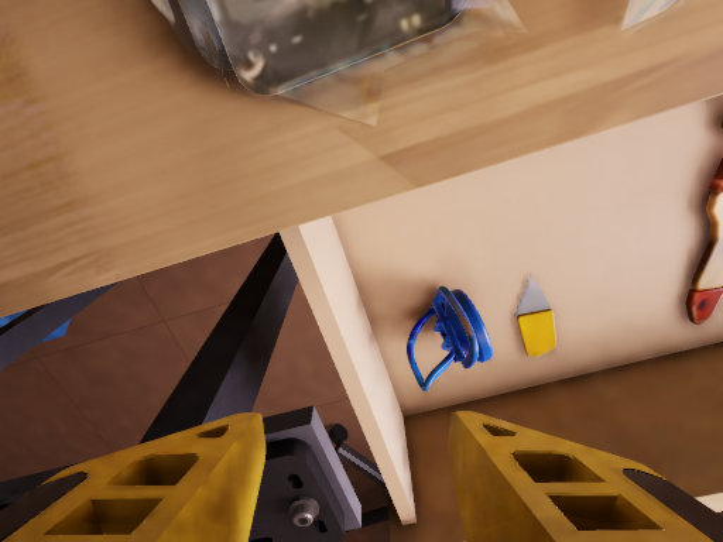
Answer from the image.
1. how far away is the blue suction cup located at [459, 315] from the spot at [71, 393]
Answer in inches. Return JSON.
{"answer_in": 51.4}
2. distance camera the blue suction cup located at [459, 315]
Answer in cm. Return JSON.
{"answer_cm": 25.2}
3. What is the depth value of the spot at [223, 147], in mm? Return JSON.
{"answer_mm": 128}
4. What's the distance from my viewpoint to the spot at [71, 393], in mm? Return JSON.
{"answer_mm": 1121}
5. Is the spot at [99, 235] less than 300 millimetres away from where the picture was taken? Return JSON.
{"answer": true}
